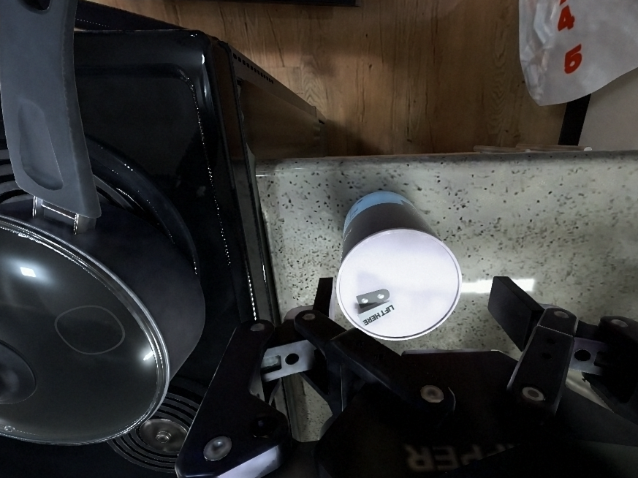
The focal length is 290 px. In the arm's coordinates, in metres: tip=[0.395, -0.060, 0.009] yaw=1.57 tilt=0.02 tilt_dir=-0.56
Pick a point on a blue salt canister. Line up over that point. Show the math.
Blue salt canister: pixel (386, 294)
Where the gripper would land: (402, 264)
Gap right in the image ~ -0.010 m
Gap up in the image ~ -0.022 m
Image right, in the arm's axes = (cos(yaw), sin(yaw)) = (cos(1.57), sin(1.57)) = (0.001, 1.000)
Image up, in the arm's axes = (-sin(yaw), cos(yaw)) = (-1.000, 0.001)
Move = gap right * image right + gap up * image up = -0.010 * (0.001, 1.000) + (-0.022) * (-1.000, 0.001) = (0.022, -0.010) m
Goal = tip + move = (0.395, -0.060) + (0.022, -0.010) = (0.417, -0.070) m
Distance to move = sqrt(0.022**2 + (-0.010)**2) = 0.024 m
Already lined up (within 0.02 m)? 0.024 >= 0.02, so no
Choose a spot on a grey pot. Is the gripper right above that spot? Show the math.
Grey pot: pixel (72, 205)
Where the gripper would land: (402, 264)
Gap right in the image ~ -0.199 m
Gap up in the image ~ 0.040 m
Image right, in the arm's axes = (cos(yaw), sin(yaw)) = (cos(1.57), sin(1.57)) = (0.001, 1.000)
Image up, in the arm's axes = (-sin(yaw), cos(yaw)) = (-1.000, 0.001)
Move = gap right * image right + gap up * image up = -0.199 * (0.001, 1.000) + 0.040 * (-1.000, 0.001) = (-0.040, -0.199) m
Goal = tip + move = (0.395, -0.060) + (-0.040, -0.199) = (0.355, -0.259) m
Distance to move = sqrt((-0.040)**2 + (-0.199)**2) = 0.203 m
Lined up (within 0.02 m)? 0.203 >= 0.02, so no
